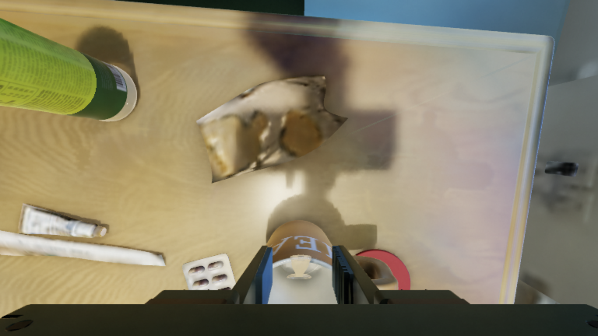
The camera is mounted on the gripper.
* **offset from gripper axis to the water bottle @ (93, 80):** 18.7 centimeters to the left, 14.0 centimeters up
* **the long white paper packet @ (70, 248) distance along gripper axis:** 15.9 centimeters
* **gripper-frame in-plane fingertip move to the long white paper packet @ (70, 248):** 27.7 centimeters to the left, 3.4 centimeters down
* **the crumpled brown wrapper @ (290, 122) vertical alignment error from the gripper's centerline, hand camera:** 11.1 centimeters up
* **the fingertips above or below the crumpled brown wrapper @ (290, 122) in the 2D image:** below
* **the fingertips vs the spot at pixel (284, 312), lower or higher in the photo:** higher
